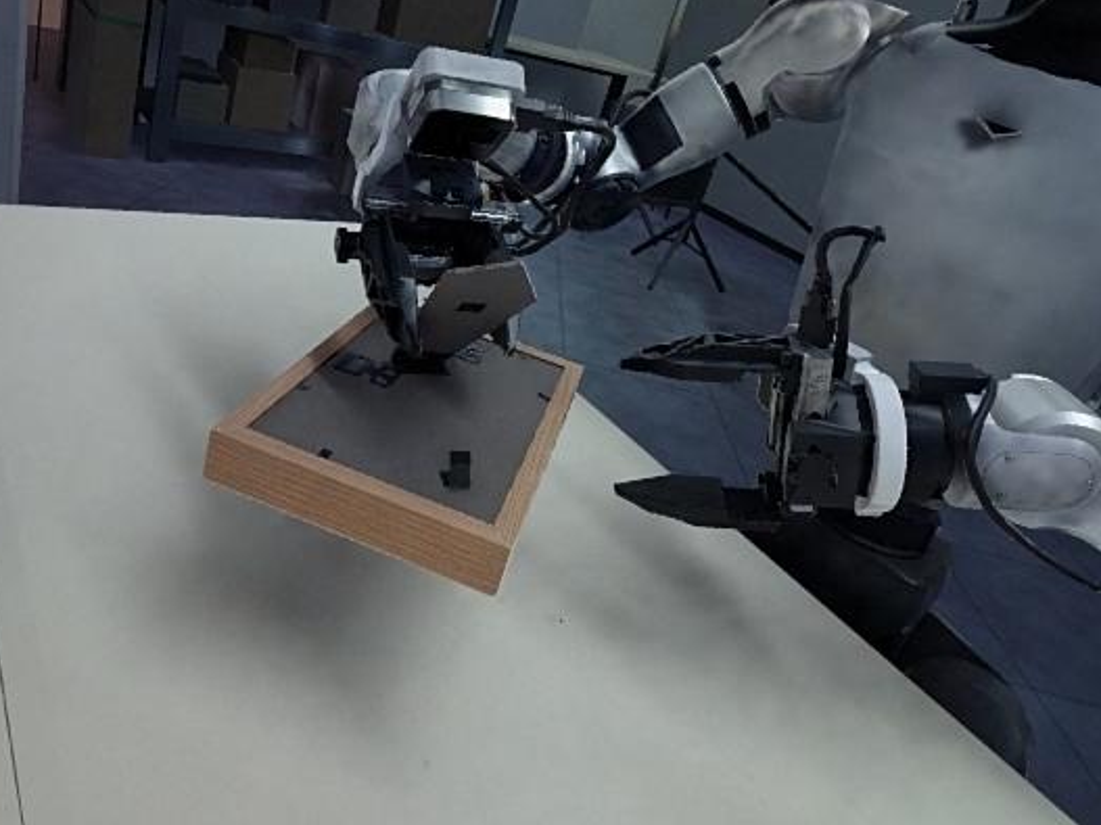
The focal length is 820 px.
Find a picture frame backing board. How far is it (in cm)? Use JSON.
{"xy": [469, 393], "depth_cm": 38.7}
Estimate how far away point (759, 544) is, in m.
0.641
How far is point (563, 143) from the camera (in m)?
0.548
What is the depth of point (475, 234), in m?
0.406
